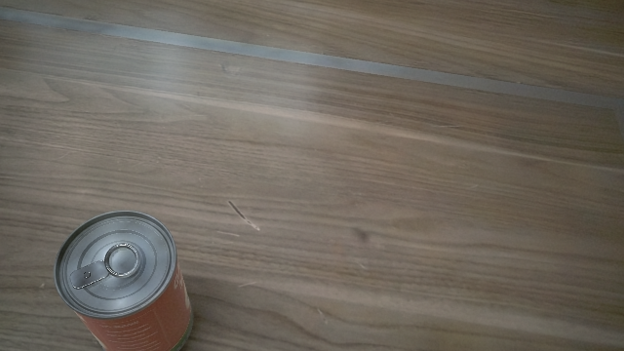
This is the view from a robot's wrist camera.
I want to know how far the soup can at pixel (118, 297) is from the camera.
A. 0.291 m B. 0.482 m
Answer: A
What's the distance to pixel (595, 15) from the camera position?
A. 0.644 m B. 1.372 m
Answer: A
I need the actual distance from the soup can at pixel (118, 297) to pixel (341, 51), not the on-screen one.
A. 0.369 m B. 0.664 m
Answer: A
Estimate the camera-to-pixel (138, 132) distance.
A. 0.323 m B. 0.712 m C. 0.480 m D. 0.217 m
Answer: C
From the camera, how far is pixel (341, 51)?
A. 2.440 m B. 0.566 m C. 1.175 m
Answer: B
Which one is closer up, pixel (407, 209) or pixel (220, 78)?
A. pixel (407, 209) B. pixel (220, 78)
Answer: A
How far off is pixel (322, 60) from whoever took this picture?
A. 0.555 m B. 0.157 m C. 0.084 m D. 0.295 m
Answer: A
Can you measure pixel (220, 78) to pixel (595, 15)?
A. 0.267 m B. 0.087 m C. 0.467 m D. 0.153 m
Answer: C
